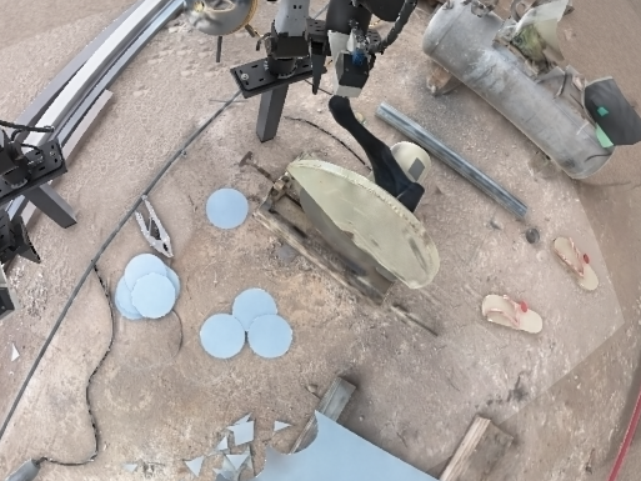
The estimated distance from the grey air compressor tank at (549, 105) to the cream sandal at (577, 262) is 0.59 metres.
Side to side, the width of the blue disc at (269, 335) is about 0.12 metres.
Going straight from the long metal tube at (79, 134) to the blue disc at (269, 335) covers 0.80 metres.
From the look of it, the grey air compressor tank at (549, 105) is 1.14 metres from the camera.
